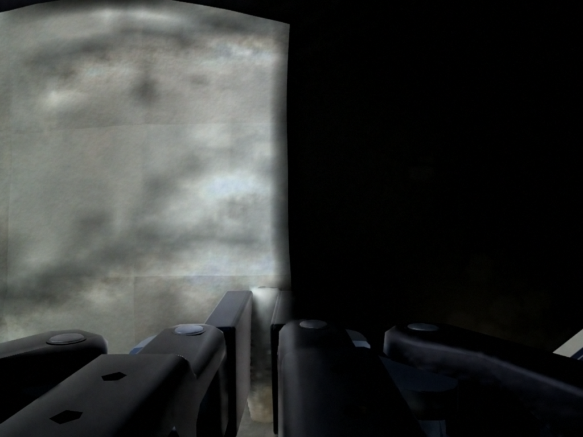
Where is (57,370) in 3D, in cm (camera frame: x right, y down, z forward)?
(-3.3, 2.2, 6.4)

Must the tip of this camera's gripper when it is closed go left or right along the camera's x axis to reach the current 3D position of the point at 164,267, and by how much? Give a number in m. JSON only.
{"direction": "left", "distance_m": 0.028}

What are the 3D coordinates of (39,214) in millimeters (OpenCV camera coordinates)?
(-76, -1, 135)

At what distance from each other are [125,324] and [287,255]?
48mm

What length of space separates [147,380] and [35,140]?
4.79 inches

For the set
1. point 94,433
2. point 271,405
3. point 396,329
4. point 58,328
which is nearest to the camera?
point 94,433

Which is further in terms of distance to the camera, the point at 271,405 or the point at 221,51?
the point at 221,51

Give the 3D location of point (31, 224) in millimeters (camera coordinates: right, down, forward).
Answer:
(-78, 2, 135)

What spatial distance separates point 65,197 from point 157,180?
29mm

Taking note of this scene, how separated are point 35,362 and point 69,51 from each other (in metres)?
0.107

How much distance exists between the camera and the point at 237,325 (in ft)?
0.287

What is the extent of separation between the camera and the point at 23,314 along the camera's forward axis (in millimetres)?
132

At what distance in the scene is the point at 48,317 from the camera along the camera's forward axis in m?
0.130

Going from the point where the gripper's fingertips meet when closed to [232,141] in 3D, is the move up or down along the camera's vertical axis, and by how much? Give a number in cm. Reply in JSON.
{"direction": "up", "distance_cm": 5.4}

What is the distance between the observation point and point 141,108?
0.135 meters

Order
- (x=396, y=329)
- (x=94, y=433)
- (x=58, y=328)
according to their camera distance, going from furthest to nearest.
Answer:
(x=58, y=328) → (x=396, y=329) → (x=94, y=433)

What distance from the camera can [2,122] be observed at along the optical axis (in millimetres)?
139

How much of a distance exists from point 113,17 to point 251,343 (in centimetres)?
10.5

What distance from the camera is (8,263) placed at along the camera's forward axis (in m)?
0.135

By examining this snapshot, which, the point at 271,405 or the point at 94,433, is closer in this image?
the point at 94,433

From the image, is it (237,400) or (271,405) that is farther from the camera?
(271,405)

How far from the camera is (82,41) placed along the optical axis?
0.448 feet

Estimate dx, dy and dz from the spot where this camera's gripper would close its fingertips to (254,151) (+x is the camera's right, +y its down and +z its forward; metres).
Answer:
(-0.004, -0.051, 0.012)

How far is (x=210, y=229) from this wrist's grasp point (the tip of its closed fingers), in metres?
0.032

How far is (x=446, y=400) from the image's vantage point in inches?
2.59

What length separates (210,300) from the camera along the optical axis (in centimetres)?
12.2

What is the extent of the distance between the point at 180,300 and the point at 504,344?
0.083 metres
